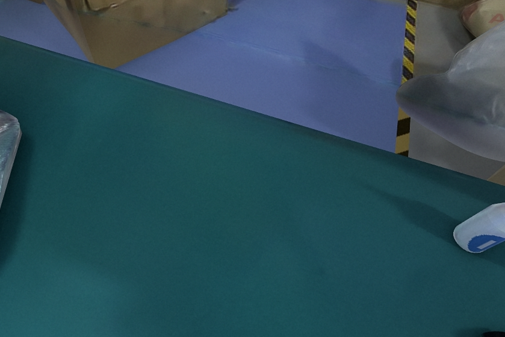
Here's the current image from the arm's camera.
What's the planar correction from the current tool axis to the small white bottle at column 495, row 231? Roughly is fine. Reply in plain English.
Move the gripper 0.23 m to the right and 0.08 m down.
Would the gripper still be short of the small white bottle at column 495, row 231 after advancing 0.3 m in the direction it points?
No.
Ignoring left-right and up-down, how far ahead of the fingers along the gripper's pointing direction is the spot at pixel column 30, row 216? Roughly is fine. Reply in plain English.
The spot at pixel column 30, row 216 is 0.25 m ahead.
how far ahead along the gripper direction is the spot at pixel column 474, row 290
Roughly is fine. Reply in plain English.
About 0.20 m along the axis.
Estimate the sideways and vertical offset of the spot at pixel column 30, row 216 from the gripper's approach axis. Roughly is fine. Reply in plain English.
To center the spot at pixel column 30, row 216 on the tool axis, the gripper moves 0.19 m to the left and 0.09 m down.
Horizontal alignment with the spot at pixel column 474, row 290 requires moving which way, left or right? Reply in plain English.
Right, no doubt.
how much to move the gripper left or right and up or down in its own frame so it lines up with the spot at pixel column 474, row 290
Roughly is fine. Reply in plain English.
The sideways and vertical offset from the gripper's axis to the spot at pixel column 474, row 290 is 0.22 m to the right and 0.14 m down.
